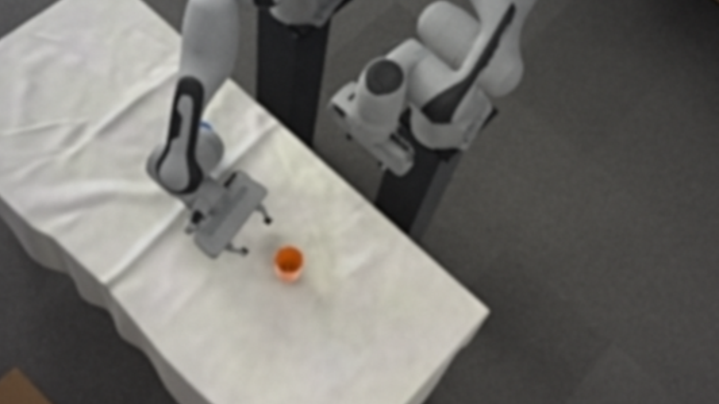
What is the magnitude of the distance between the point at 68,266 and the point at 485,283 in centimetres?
134.4

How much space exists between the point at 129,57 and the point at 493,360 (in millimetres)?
1437

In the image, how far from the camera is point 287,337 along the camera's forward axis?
6.360 feet

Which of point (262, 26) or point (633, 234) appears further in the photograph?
point (633, 234)

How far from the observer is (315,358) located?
1.926 meters

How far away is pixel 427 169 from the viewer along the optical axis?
2193mm

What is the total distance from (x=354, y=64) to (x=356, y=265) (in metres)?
1.286

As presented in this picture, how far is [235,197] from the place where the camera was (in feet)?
6.332

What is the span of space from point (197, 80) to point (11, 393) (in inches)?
38.85

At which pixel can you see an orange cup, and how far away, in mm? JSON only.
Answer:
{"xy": [289, 254], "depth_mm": 1978}

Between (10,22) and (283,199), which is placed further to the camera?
(10,22)

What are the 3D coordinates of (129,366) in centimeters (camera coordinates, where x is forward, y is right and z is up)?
(258.8, -68.6, -49.1)

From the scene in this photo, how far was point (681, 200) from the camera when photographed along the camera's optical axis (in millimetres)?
3058

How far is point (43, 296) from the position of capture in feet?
8.680

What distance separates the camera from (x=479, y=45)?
1540 mm

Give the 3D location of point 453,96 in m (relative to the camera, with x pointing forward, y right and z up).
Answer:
(1.532, 0.168, 0.189)

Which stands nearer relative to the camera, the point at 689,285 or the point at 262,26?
the point at 262,26

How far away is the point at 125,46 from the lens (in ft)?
7.231
